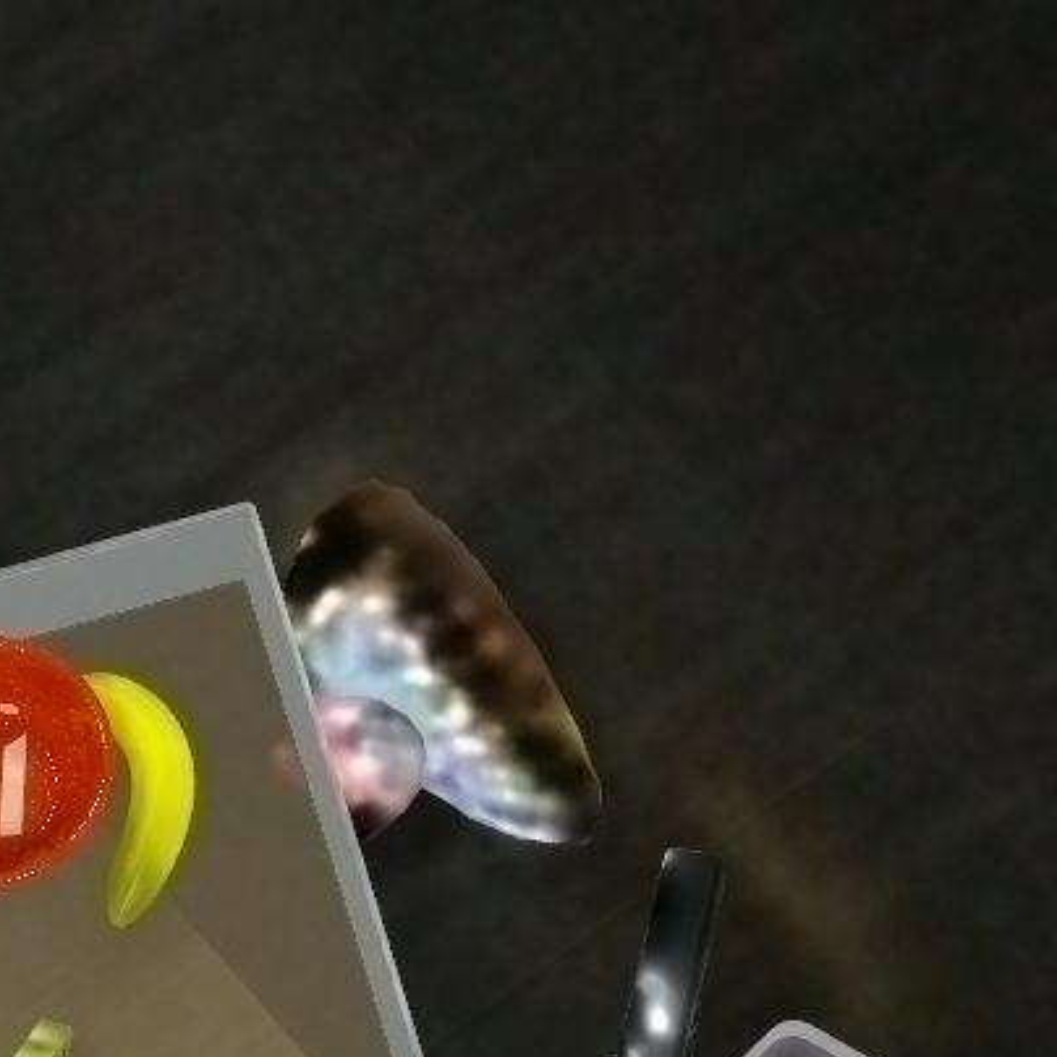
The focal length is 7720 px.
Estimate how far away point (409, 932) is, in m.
5.685
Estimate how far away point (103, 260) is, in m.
5.898
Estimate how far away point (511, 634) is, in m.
5.735
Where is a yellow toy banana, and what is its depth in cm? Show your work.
Location: (132, 862)
Edges: (133, 680), (156, 896)
Size in pixels = √((156 - 133)² + (896 - 680)²) = 217 px
True size ≈ 13.6 cm
Depth = focal length · true size / size in pixels = 7720 · 13.6 / 217 = 483.8 cm
